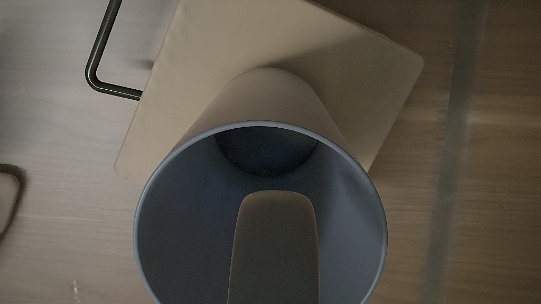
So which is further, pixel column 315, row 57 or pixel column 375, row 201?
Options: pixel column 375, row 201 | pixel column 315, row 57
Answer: pixel column 315, row 57
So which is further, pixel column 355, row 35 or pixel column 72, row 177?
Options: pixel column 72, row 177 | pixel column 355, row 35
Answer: pixel column 72, row 177
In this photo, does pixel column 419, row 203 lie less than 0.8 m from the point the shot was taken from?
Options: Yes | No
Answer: Yes
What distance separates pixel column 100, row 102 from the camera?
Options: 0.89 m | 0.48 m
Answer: 0.48 m
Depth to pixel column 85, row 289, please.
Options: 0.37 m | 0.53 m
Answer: 0.53 m
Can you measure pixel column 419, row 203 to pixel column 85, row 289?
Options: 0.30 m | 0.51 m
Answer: 0.30 m
